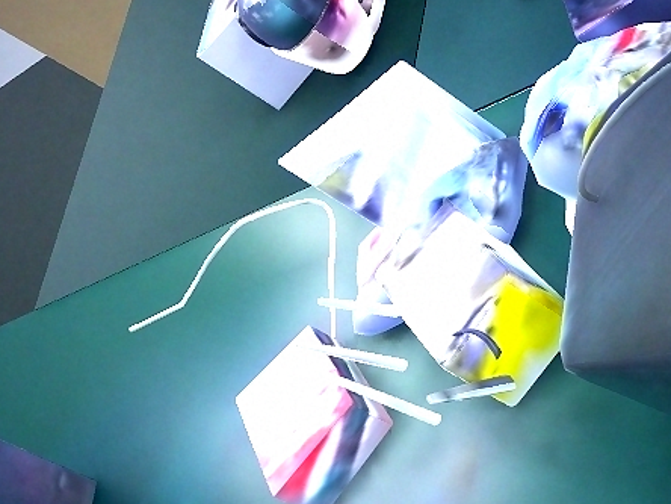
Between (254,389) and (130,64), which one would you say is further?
(130,64)

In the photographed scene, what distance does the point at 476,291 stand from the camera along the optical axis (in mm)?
1044

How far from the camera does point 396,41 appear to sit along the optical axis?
4.794 feet

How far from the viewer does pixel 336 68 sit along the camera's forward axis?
1.491m

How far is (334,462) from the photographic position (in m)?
1.170

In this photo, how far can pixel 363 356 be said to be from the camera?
1083 millimetres

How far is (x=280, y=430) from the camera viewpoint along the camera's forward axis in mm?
1207

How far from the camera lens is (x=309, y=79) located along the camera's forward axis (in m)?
1.572

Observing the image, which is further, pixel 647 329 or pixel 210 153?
pixel 210 153

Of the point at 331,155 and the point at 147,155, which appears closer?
the point at 331,155

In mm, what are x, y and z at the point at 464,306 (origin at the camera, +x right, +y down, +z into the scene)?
(99, 42, 1048)

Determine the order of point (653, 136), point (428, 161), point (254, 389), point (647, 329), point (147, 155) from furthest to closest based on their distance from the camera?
1. point (147, 155)
2. point (254, 389)
3. point (428, 161)
4. point (653, 136)
5. point (647, 329)

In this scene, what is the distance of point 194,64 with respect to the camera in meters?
1.838

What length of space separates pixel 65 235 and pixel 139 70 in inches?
10.44

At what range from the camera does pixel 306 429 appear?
118.0 centimetres

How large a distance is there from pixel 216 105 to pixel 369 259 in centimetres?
56.6

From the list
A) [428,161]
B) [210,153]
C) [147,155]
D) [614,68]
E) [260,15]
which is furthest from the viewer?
[147,155]

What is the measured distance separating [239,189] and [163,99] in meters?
0.337

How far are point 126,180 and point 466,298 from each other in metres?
0.879

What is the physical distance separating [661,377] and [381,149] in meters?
0.413

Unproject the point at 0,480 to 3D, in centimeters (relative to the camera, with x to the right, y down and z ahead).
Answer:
(-35.1, 23.9, 144.0)

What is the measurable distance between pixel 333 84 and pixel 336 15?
0.100 m

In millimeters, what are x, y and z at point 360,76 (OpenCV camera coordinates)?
(27, -191, 1486)
